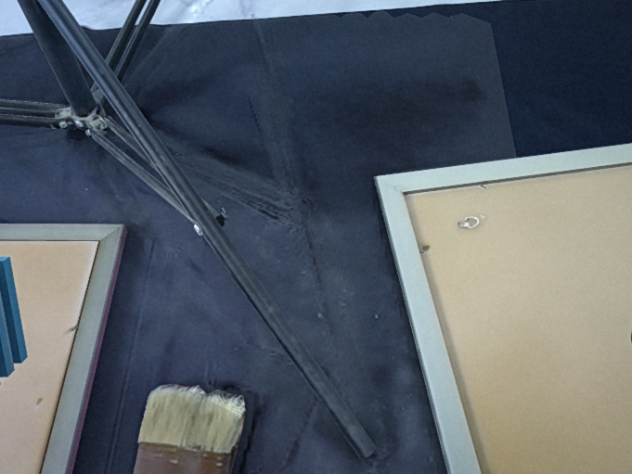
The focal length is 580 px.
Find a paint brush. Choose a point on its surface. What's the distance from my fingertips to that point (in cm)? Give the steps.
Where the fingertips would meet: at (324, 299), depth ≈ 8.7 cm
Paint brush: at (176, 449), depth ≈ 45.8 cm
Forward = object depth − fingertip depth = 45.8 − 8.7 = 37.1 cm
Right of the fingertips ≈ -10.4 cm
Down from the fingertips ≈ 15.4 cm
Distance = √(forward² + right² + down²) = √(37.1² + (-10.4)² + 15.4²) = 41.5 cm
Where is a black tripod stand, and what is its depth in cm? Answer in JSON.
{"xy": [59, 23], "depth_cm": 45.2}
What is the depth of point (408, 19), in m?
0.753
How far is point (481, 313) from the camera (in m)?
0.521
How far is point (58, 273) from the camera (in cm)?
54.8
